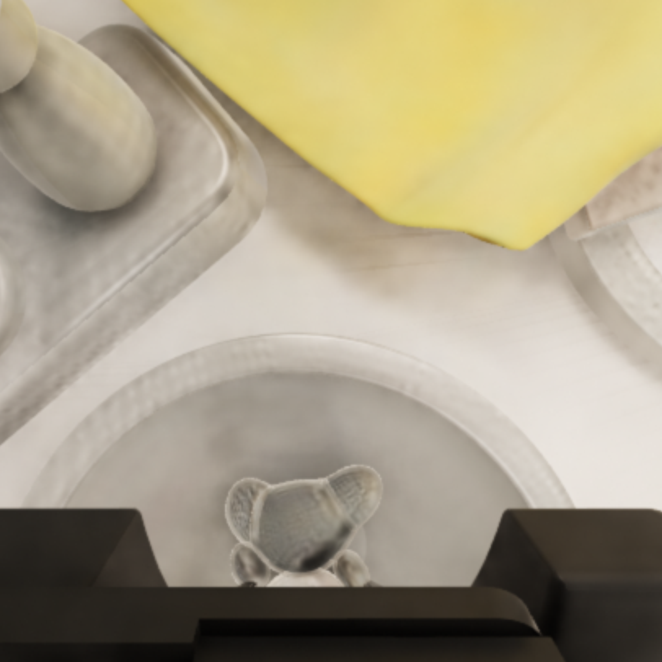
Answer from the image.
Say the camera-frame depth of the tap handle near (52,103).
I'd say 6.8 cm.
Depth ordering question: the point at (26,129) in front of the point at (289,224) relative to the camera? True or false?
True
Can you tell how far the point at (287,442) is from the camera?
15.8 cm or so.
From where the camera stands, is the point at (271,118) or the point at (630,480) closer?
Should be the point at (271,118).
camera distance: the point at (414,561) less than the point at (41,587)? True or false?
False
